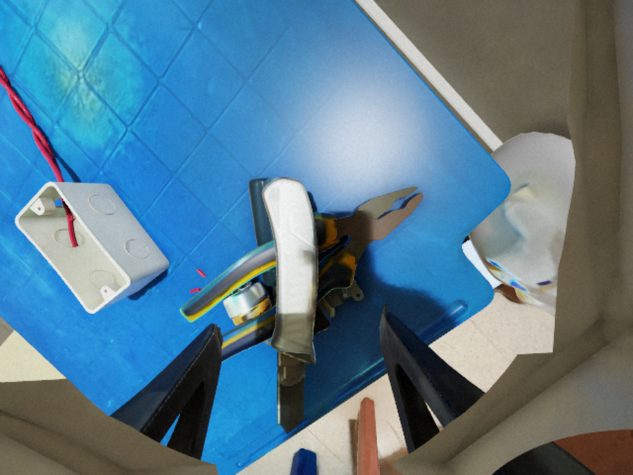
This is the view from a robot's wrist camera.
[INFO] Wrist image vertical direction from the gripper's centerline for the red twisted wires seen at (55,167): Up
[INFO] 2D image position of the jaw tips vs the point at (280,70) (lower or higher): Lower
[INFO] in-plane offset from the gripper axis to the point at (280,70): Left by 1.4 cm, then up by 10.0 cm
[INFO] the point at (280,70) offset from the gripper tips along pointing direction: 16.2 cm
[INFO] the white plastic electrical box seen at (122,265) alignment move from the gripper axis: Left by 14.7 cm, then down by 3.5 cm
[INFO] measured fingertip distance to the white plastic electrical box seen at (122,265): 17.9 cm
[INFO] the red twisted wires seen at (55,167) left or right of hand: Left
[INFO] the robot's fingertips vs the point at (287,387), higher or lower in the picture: Higher
